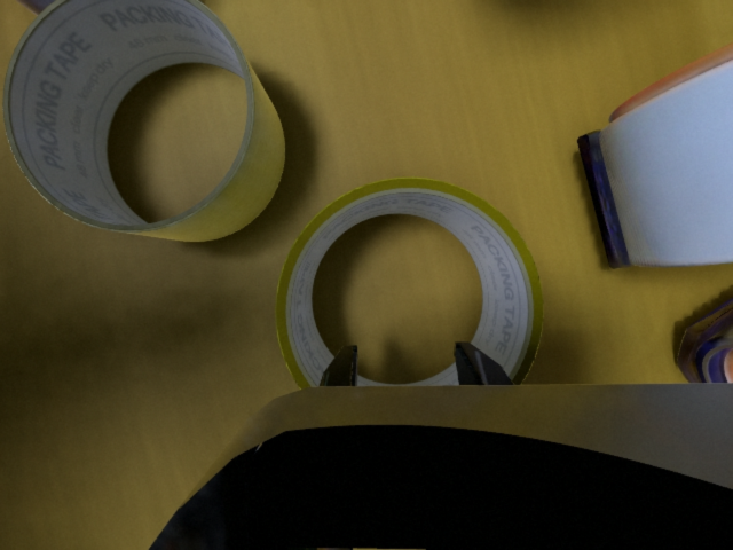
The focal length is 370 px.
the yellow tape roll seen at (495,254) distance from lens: 5 inches
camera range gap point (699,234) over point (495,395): 3 inches
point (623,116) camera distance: 5 inches
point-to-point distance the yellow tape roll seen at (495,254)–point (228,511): 5 inches
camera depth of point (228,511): 1 inch
